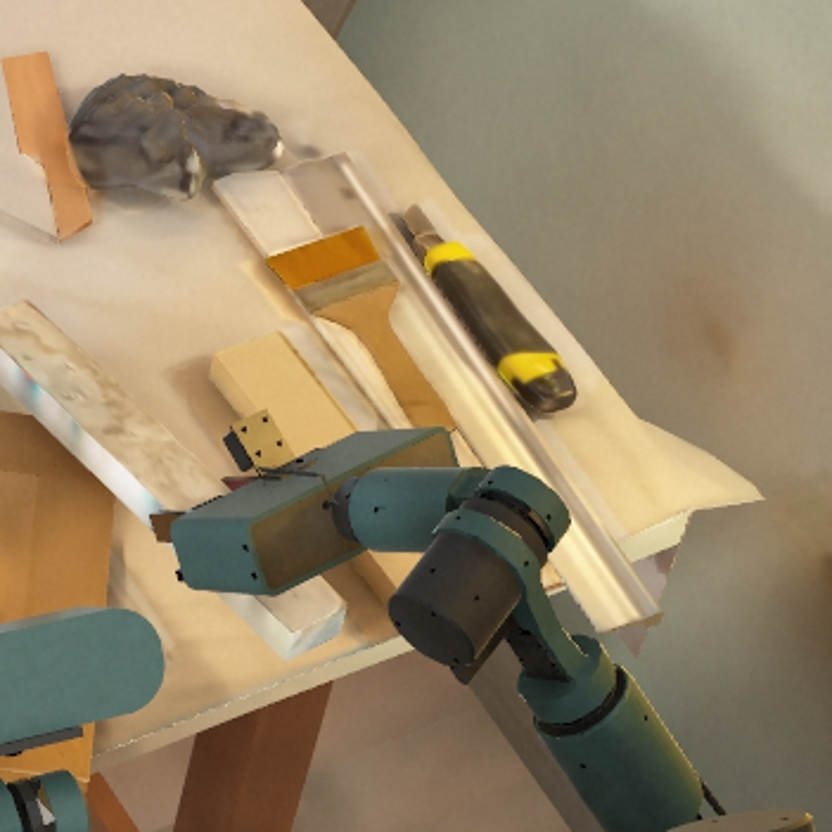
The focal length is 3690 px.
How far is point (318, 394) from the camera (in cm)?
228.0
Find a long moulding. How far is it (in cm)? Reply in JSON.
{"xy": [444, 352], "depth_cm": 233.7}
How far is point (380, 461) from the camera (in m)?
2.046
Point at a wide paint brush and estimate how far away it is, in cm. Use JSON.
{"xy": [318, 273], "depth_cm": 236.6}
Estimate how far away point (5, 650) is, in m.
1.436
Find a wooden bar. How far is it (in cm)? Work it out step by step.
Pixel: (126, 430)
Endpoints: (65, 445), (122, 386)
Span in the image = √((122 − 65)² + (445 − 386)²) = 82 px
Real span ≈ 5.0 cm
Distance from the camera = focal length × real span ÷ span in the image = 3690 × 5.0 ÷ 82 = 225.0 cm
